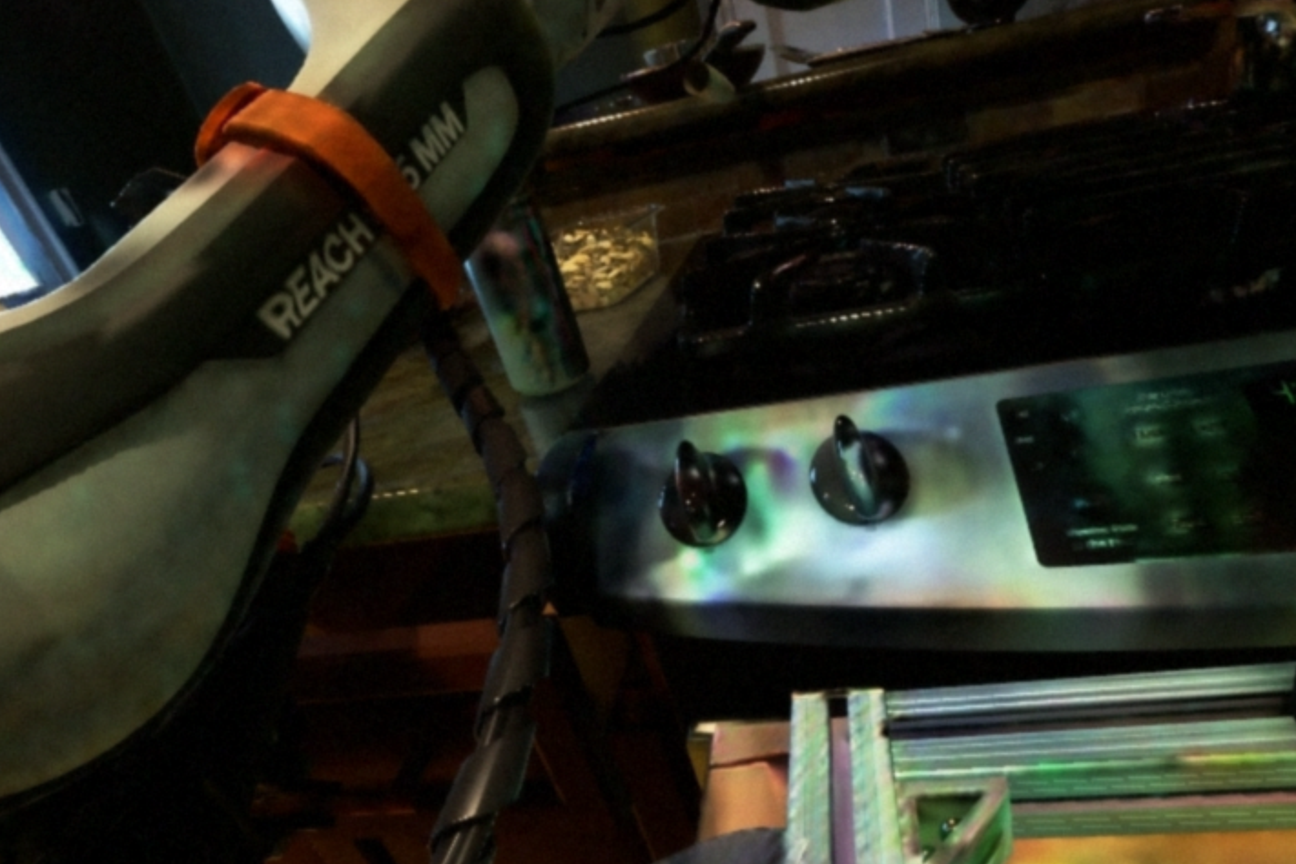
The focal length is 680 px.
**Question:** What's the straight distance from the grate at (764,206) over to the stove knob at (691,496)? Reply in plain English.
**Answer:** Measured point to point, the grate at (764,206) and the stove knob at (691,496) are 43.6 centimetres apart.

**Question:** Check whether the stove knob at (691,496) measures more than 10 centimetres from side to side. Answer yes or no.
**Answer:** no

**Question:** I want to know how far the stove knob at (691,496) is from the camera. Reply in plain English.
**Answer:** The stove knob at (691,496) appears at a camera distance of 31.5 centimetres.

